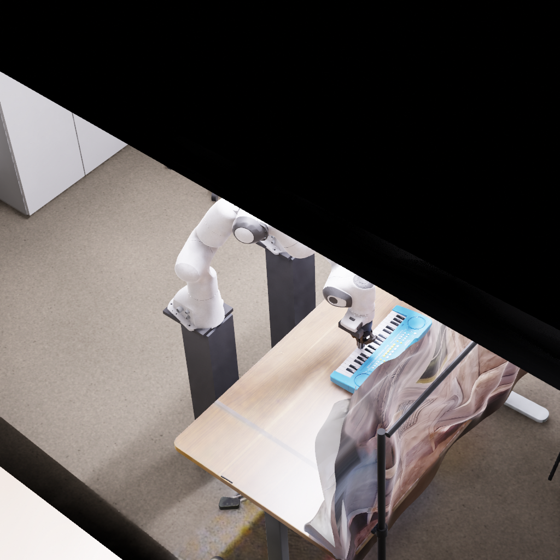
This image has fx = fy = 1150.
closest to lens, the spot at pixel (150,130) or the spot at pixel (358,297) ... spot at pixel (150,130)
closest to lens, the spot at pixel (529,462) or the spot at pixel (113,51) ... spot at pixel (113,51)
closest to lens, the spot at pixel (13,412) or the spot at pixel (315,38) ... spot at pixel (315,38)
